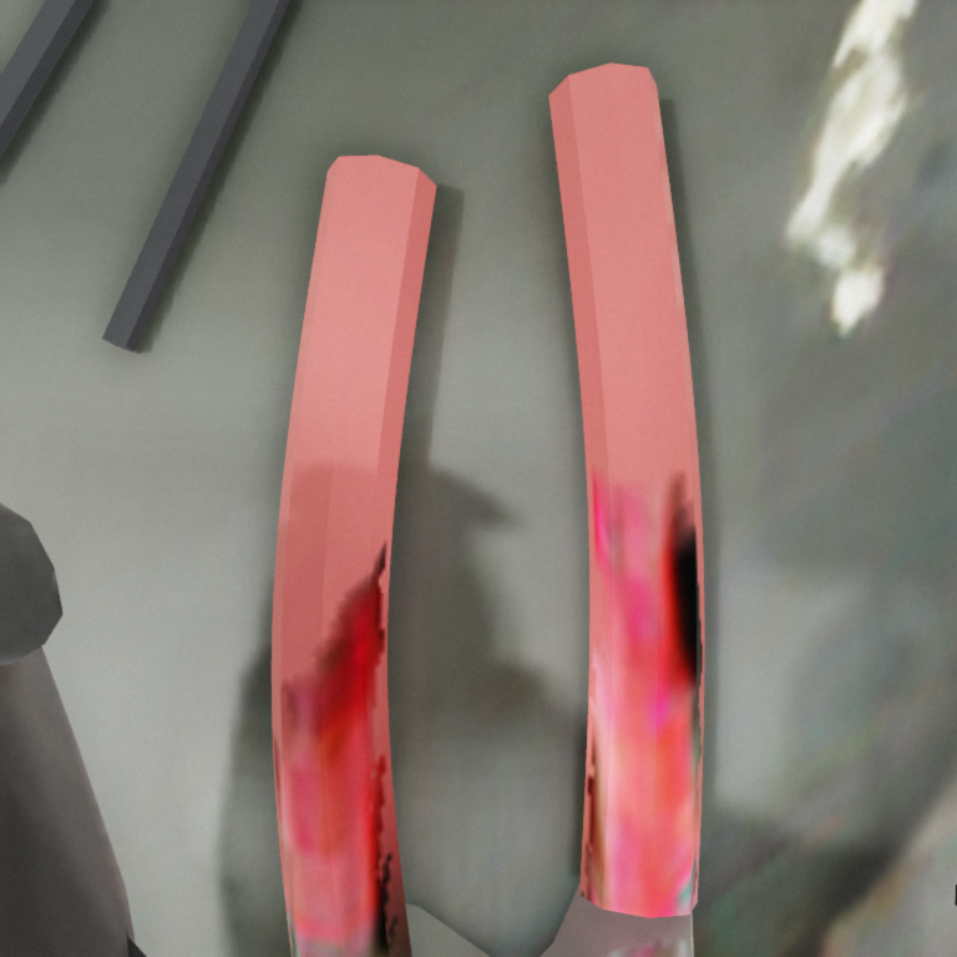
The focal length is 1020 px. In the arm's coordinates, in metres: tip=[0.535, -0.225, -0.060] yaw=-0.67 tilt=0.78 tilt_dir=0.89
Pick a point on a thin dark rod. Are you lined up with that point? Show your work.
Thin dark rod: at (150, 269)
Spot straight below the gripper: (520, 625)
Error right in the picture ≈ -0.048 m
Error up in the picture ≈ 0.046 m
Picture right, in the arm's axes = (cos(yaw), sin(yaw)) = (cos(-0.67), sin(-0.67)) = (0.784, -0.621)
Picture up, in the arm's axes = (-sin(yaw), cos(yaw)) = (0.621, 0.784)
Move = error right · picture right + error up · picture up = -0.048 · (0.784, -0.621) + 0.046 · (0.621, 0.784) = (-0.009, 0.066) m
New position = tip + move = (0.535, -0.225) + (-0.009, 0.066) = (0.526, -0.159) m
Distance to move = √((-0.009)² + 0.066²) = 0.067 m
Lined up (within 0.02 m)? 0.067 ≥ 0.02, so no
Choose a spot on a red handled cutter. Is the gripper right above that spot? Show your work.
Red handled cutter: at (602, 182)
Spot straight below the gripper: (520, 625)
Error right in the picture ≈ 0.010 m
Error up in the picture ≈ 0.054 m
Picture right, in the arm's axes = (cos(yaw), sin(yaw)) = (cos(-0.67), sin(-0.67)) = (0.784, -0.621)
Picture up, in the arm's axes = (-sin(yaw), cos(yaw)) = (0.621, 0.784)
Move = error right · picture right + error up · picture up = 0.010 · (0.784, -0.621) + 0.054 · (0.621, 0.784) = (0.041, 0.036) m
New position = tip + move = (0.535, -0.225) + (0.041, 0.036) = (0.576, -0.189) m
Distance to move = √(0.041² + 0.036²) = 0.055 m
Lined up (within 0.02 m)? 0.055 ≥ 0.02, so no
